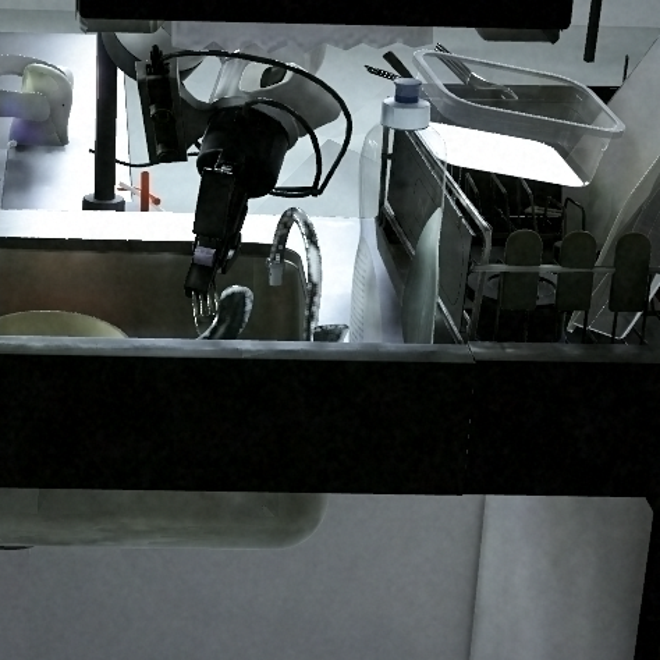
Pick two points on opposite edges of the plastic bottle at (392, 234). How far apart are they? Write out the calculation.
Real size ≈ 5.9 cm
Endpoints: (359, 232), (439, 237)
Size in pixels = √((439 − 359)² + (237 − 232)²) = 80 px
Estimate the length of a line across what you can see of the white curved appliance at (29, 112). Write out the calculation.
Real size ≈ 11.5 cm
Endpoints: (27, 57), (31, 144)
Size in pixels = √((31 − 27)² + (144 − 57)²) = 87 px
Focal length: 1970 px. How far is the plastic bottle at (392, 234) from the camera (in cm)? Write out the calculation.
Distance = focal length × real size ÷ size in pixels = 1970 × 5.9 ÷ 80 = 145.3 cm
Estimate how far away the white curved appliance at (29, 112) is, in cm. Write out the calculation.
Distance = focal length × real size ÷ size in pixels = 1970 × 11.5 ÷ 87 = 260.4 cm
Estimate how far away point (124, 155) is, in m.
2.60
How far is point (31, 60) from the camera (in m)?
2.58
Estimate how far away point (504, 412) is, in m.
1.40
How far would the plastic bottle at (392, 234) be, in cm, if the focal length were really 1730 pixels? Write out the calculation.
Distance = focal length × real size ÷ size in pixels = 1730 × 5.9 ÷ 80 = 127.6 cm
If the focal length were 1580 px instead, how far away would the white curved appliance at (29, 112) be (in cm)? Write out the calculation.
Distance = focal length × real size ÷ size in pixels = 1580 × 11.5 ÷ 87 = 208.9 cm
